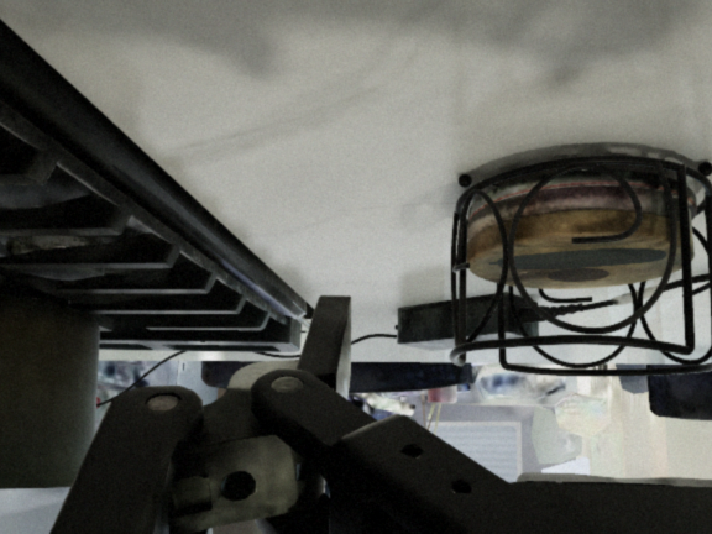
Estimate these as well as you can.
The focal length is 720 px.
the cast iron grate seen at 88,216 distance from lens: 0.320 meters.
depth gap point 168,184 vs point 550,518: 0.266 meters.
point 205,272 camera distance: 0.428 meters.
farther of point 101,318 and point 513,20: Point 101,318.
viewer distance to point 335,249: 0.443 meters.
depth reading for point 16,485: 0.410 meters.
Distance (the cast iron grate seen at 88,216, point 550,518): 0.282 meters.
